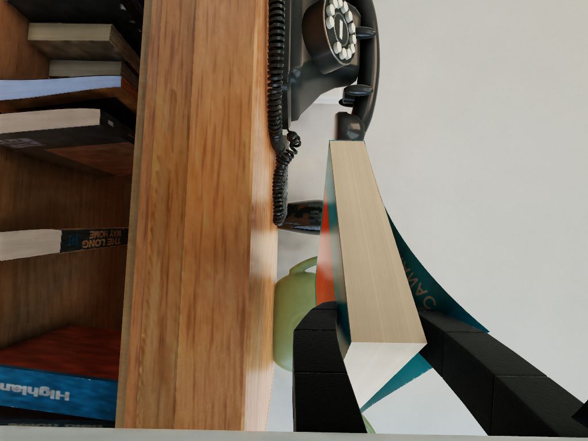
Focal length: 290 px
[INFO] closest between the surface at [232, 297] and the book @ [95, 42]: surface at [232, 297]
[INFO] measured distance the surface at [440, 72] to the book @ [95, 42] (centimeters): 68
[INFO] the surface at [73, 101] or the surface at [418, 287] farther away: surface at [73, 101]
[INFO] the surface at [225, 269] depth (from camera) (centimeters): 21
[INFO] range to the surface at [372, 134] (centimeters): 67
